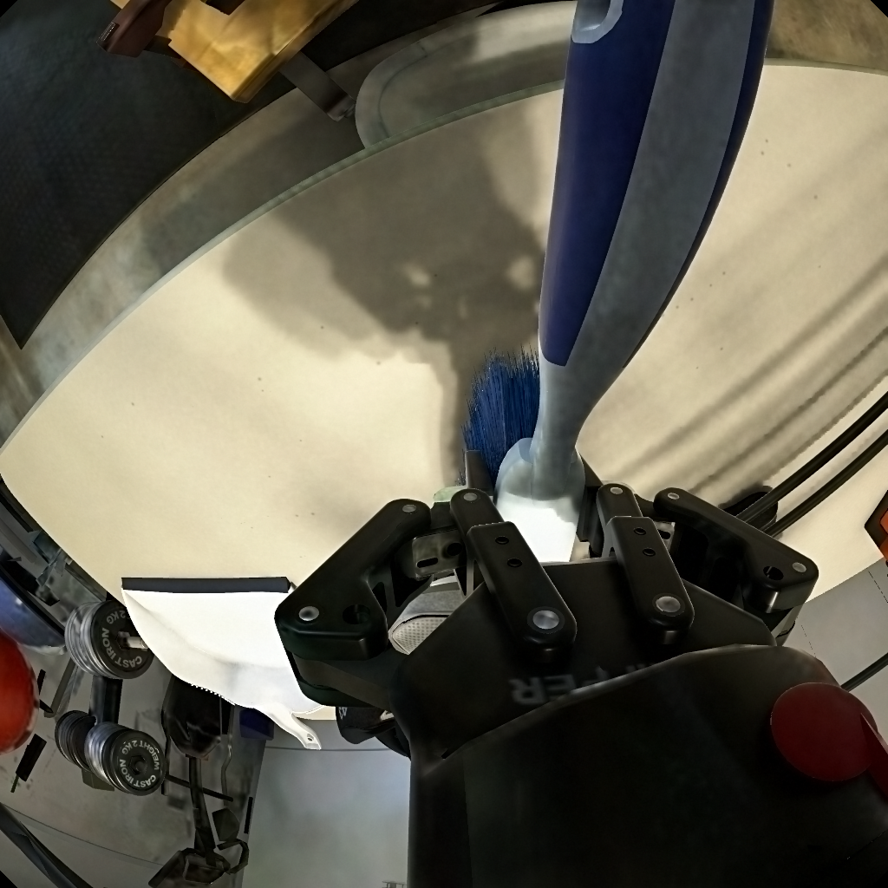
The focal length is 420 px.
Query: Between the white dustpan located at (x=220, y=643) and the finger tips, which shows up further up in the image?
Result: In the image, the finger tips appear further up.
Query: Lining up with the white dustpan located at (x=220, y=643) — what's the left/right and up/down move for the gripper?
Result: To aim the arm at the white dustpan located at (x=220, y=643), jog it 0.297 meters to the left and 0.299 meters down.
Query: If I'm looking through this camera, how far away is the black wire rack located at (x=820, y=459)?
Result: From where the picture was taken, the black wire rack located at (x=820, y=459) is about 0.202 meters away.
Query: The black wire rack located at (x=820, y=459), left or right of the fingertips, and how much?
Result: With respect to the gripper tips, the lateral displacement of the black wire rack located at (x=820, y=459) is 0.217 meters to the right.
